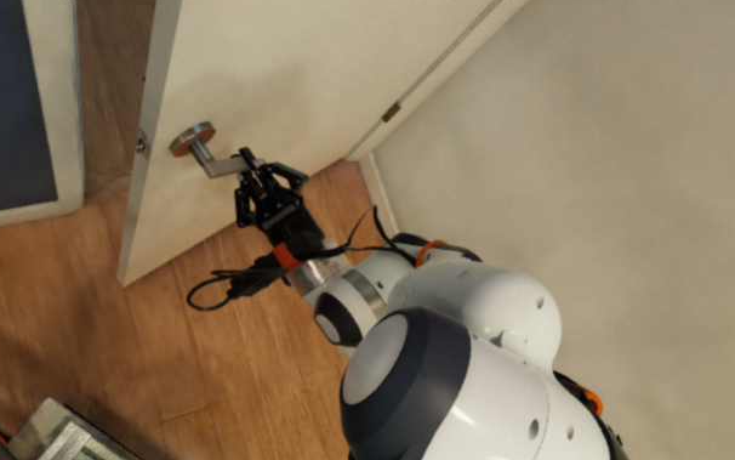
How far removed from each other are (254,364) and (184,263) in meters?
0.348

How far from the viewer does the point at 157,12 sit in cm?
53.5

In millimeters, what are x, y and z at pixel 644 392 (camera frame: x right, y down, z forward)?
(545, 321, 1207)

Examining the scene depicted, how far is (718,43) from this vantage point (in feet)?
3.161

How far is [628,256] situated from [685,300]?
0.423 ft

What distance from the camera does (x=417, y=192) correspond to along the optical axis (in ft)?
5.781

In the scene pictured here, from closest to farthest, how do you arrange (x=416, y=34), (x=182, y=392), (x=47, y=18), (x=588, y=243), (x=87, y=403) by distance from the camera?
(x=47, y=18)
(x=416, y=34)
(x=588, y=243)
(x=87, y=403)
(x=182, y=392)

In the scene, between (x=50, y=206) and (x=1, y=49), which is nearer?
(x=1, y=49)

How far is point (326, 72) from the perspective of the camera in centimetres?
94.2

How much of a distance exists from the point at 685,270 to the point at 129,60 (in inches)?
61.54

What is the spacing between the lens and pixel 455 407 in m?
0.356

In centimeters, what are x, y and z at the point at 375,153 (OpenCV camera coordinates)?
(2.3, -24.4, 193.0)

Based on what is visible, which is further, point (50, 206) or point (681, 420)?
point (50, 206)

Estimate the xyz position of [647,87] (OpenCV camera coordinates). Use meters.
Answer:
(0.484, -0.246, 1.080)

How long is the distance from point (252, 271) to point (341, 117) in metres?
0.651

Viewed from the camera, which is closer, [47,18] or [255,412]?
[47,18]

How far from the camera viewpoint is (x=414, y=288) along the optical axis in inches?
21.08

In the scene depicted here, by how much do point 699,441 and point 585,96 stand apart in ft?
2.212

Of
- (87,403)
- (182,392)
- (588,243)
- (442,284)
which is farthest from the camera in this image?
(182,392)

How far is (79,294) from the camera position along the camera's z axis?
1.536 m

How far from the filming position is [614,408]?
1.281 m

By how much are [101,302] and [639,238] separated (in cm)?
129.5

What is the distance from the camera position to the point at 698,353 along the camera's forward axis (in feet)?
3.585
